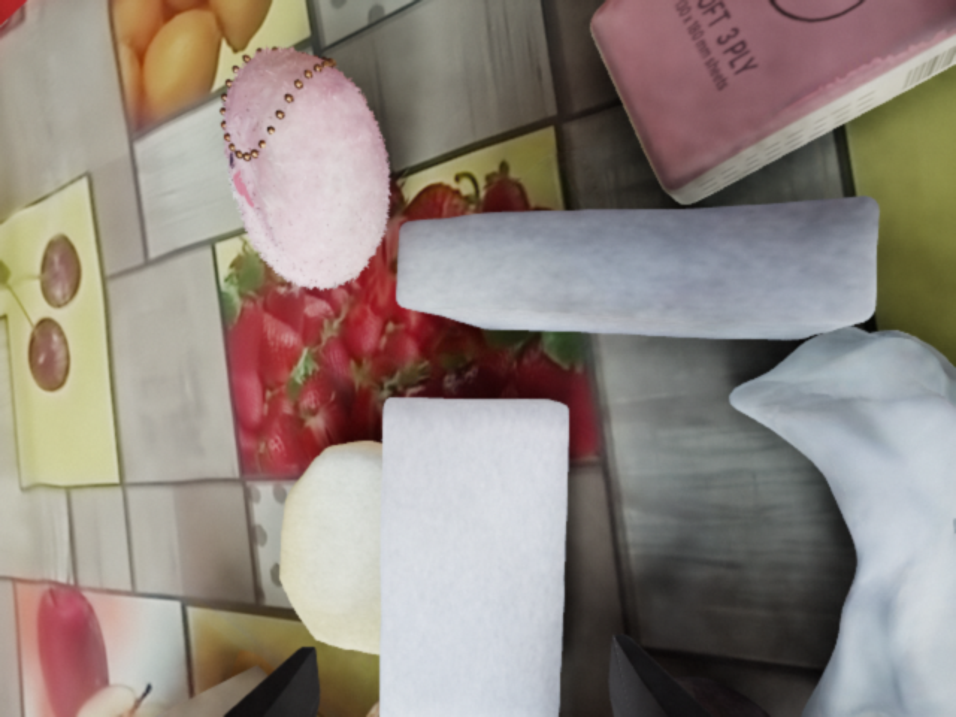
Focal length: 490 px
[request] How far forward until the jaws are level with the white rectangular block at column 499, row 657?
[reply] 24 mm forward.
[request] How far into the scene is the pink plush pendant at column 292, row 177, counting from the camera?
[reply] The pink plush pendant at column 292, row 177 sits about 127 mm away.
[request] How far must I translate sideways so my jaws align with the pink plush pendant at column 292, row 177?
[reply] 45 mm to the left, approximately.
[request] quick one: wrist camera frame, up or down for the fingers to point at the pink plush pendant at column 292, row 177
[reply] Direction: up.
[request] In the wrist camera image, what side-to-side and up-down translation aligns the tool tip with the spot at column 100, row 136?
[reply] The move is 185 mm to the left and 135 mm up.
[request] The spot at column 172, row 553: still ahead of the fingertips after they advance 160 mm in the direction they face? Answer yes or no.
[reply] No.
[request] Along the approach vector, what's the offset from the TCP to the spot at column 100, row 136?
[reply] About 179 mm.
[request] How far is the spot at column 620, row 59 from the end of the gripper fingers?
[reply] About 143 mm straight-line.
